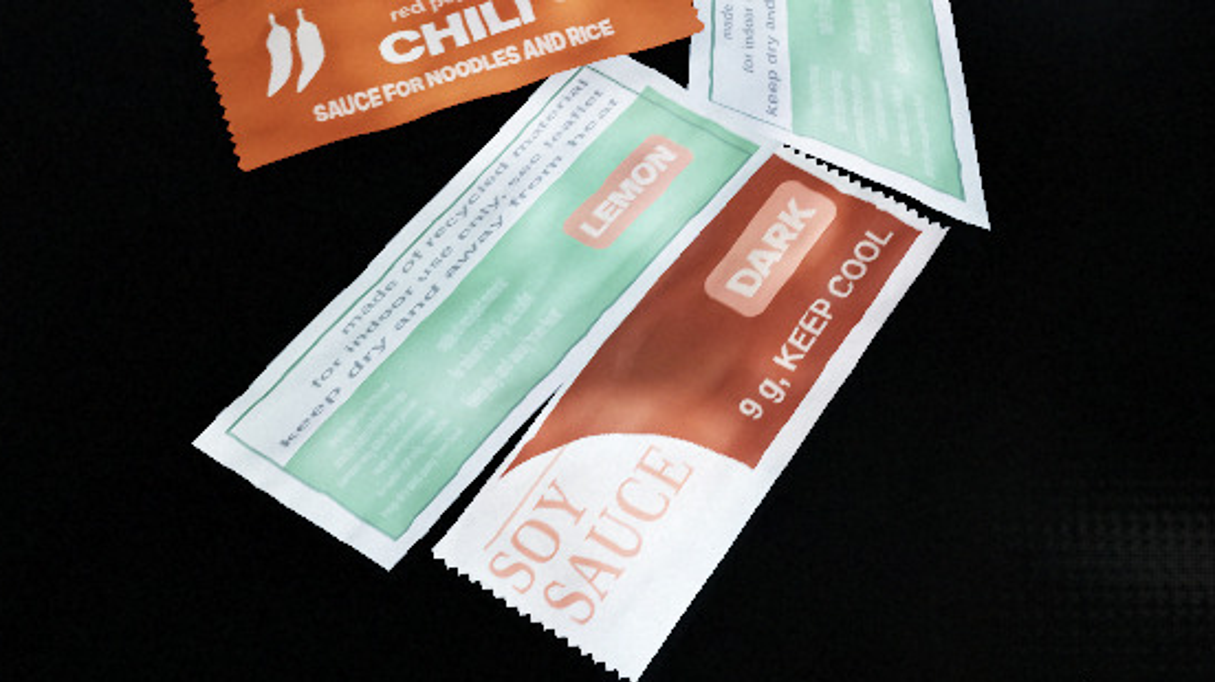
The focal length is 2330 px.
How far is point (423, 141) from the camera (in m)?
0.375
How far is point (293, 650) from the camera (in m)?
0.338
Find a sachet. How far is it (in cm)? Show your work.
Position in the image: (705, 339)
Endpoints: (607, 334), (787, 459)
Apparent size = √((787 − 607)² + (459 − 334)²) = 219 px
True size ≈ 3.5 cm
Distance from the camera = focal length × true size ÷ apparent size = 2330 × 3.5 ÷ 219 = 37.2 cm
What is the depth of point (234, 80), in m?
0.380
